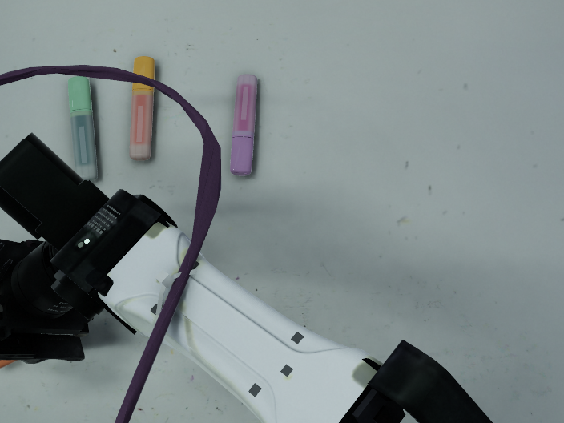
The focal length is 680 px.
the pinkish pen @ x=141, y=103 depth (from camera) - 73.9 cm
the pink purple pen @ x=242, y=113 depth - 74.1 cm
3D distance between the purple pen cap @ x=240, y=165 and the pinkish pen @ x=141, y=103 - 13.1 cm
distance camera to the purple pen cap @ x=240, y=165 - 71.9 cm
